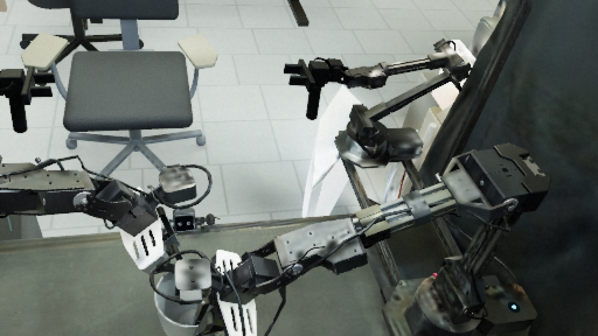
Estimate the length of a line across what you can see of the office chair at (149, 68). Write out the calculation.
Physical size ≈ 57.3 cm
Opposite edges: (64, 113), (205, 39)
Size in pixels = sqrt((205 - 64)^2 + (113 - 39)^2) = 159 px
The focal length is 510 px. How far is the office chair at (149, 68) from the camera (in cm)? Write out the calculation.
Distance from the camera = focal length * physical size / size in pixels = 510 * 57.3 / 159 = 183.8 cm
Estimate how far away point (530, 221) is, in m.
1.08
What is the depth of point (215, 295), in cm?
75.5
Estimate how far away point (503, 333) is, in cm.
101.9
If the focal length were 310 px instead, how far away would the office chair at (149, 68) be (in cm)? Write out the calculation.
Distance from the camera = focal length * physical size / size in pixels = 310 * 57.3 / 159 = 111.7 cm
